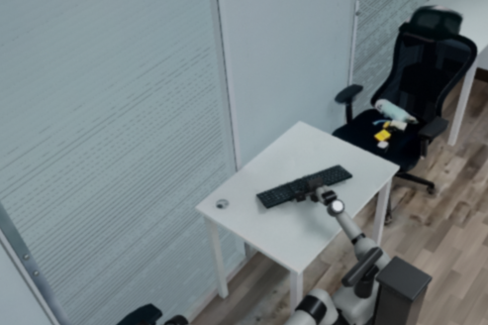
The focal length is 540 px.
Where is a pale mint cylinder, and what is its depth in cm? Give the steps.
Pixel: (384, 109)
Edges: (376, 101), (412, 122)
Size in pixels = sqrt((412 - 376)^2 + (122 - 101)^2) = 42 px
Physical size: about 26.5 cm
Depth = focal length * physical size / size in pixels = 540 * 26.5 / 42 = 340.7 cm
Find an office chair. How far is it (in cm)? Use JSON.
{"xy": [437, 36], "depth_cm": 315.2}
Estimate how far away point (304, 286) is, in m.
3.069
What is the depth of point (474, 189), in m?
3.477
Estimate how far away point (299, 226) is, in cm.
237.5
